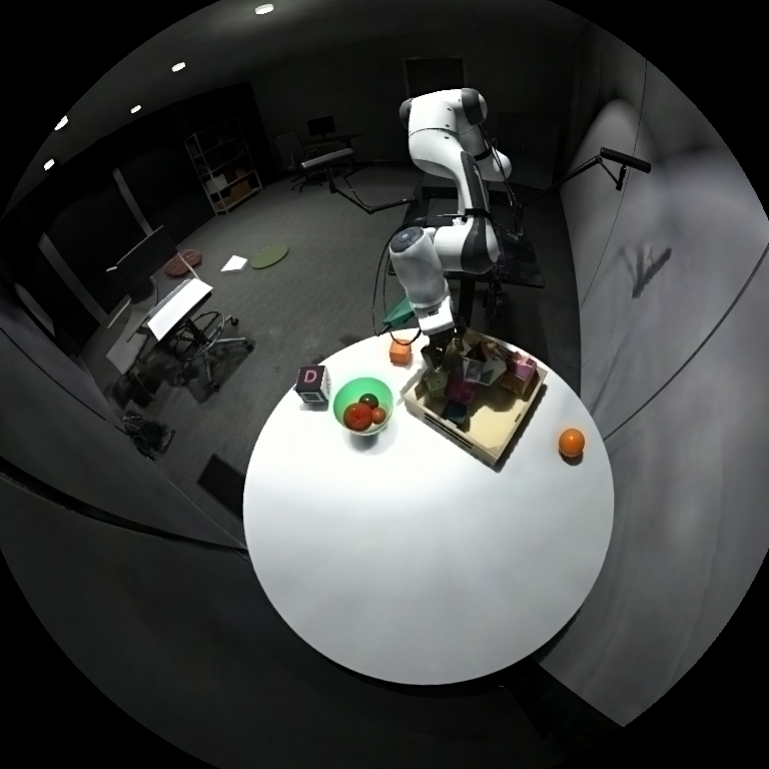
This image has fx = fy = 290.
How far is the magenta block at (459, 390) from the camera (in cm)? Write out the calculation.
True span ≈ 7.6 cm
Opposite edges: (445, 386), (474, 395)
Apparent span = √((474 - 445)² + (395 - 386)²) = 30 px
Depth = focal length · true span / apparent span = 290 · 7.6 / 30 = 73.5 cm
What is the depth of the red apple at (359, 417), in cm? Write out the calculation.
True span ≈ 7.1 cm
Opposite edges: (343, 417), (373, 417)
Apparent span = 373 - 343 = 30 px
Depth = focal length · true span / apparent span = 290 · 7.1 / 30 = 68.6 cm
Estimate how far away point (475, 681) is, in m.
0.688
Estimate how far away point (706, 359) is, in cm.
42.1
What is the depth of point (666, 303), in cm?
65.6
